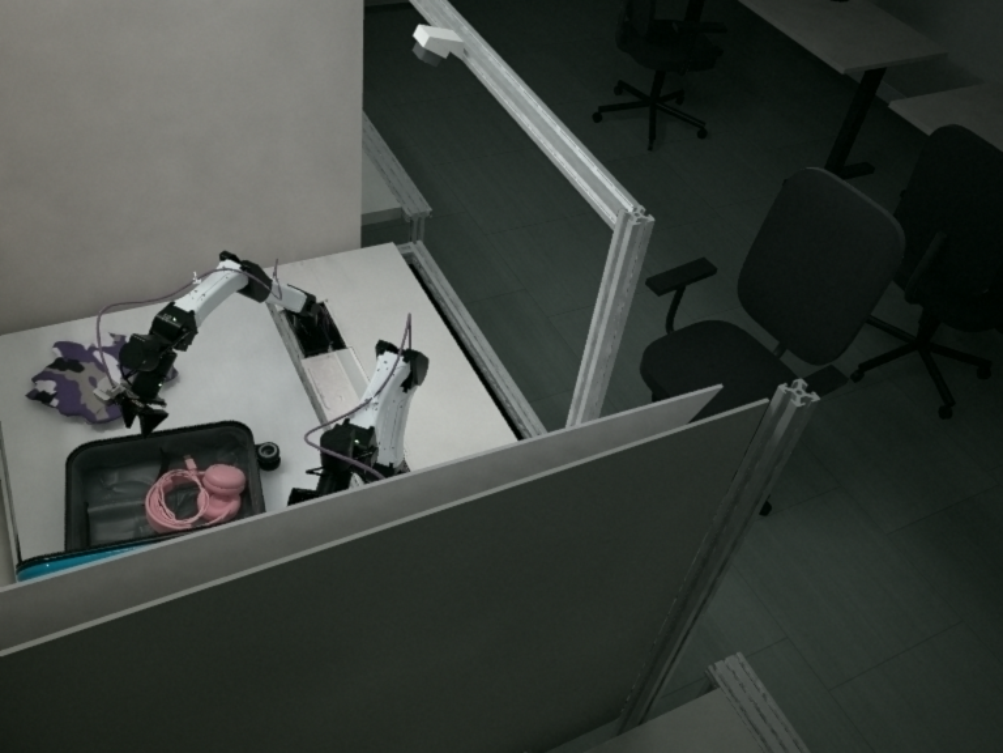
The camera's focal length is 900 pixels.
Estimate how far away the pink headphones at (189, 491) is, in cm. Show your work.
True span ≈ 21.1 cm
Endpoints: (146, 499), (245, 481)
Span in pixels = √((245 − 146)² + (499 − 481)²) = 101 px
Distance from the camera = focal length × true span / span in pixels = 900 × 21.1 / 101 = 188.0 cm
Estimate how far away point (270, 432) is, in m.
2.237
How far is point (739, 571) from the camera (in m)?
3.016
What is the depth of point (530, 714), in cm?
162.5
